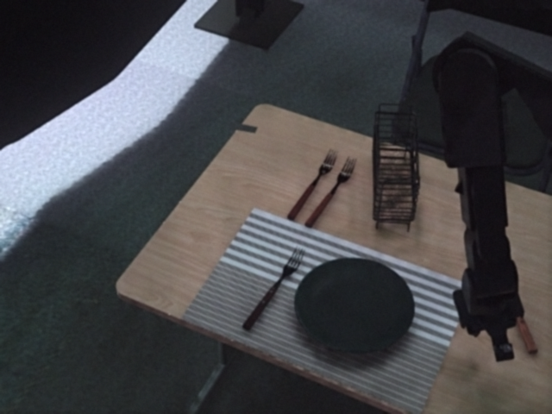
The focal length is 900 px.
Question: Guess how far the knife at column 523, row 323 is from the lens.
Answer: 1.58 metres

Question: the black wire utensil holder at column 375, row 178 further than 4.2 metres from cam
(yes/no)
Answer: no

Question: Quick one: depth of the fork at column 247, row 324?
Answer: 1.57 metres

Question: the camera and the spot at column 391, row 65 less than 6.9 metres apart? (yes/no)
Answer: yes

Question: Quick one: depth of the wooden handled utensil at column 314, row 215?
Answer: 1.76 metres

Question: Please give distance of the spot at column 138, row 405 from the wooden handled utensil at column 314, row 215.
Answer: 0.74 metres

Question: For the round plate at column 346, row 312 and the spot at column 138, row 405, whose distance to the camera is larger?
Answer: the spot at column 138, row 405

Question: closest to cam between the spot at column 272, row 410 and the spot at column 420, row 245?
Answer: the spot at column 420, row 245

